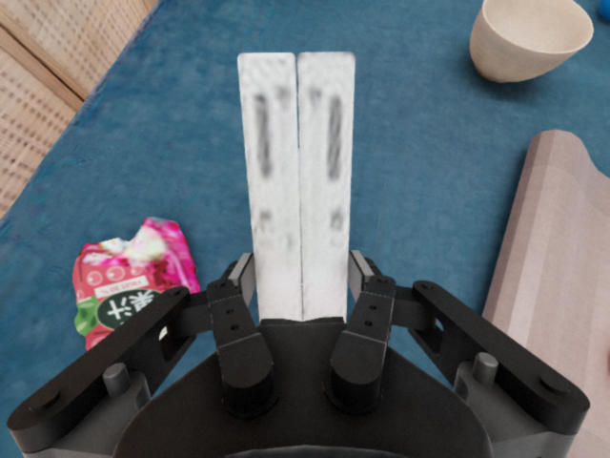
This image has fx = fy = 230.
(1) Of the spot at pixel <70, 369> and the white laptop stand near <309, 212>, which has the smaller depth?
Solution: The spot at pixel <70, 369>
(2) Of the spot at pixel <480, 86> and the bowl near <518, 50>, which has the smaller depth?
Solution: The bowl near <518, 50>
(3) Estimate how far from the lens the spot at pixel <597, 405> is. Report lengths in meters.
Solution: 0.180 m
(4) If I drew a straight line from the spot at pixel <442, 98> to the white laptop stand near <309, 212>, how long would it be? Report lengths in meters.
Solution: 0.275 m
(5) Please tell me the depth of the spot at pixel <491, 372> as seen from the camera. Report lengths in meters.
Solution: 0.063 m
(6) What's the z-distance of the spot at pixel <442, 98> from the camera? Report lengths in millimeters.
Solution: 288 mm
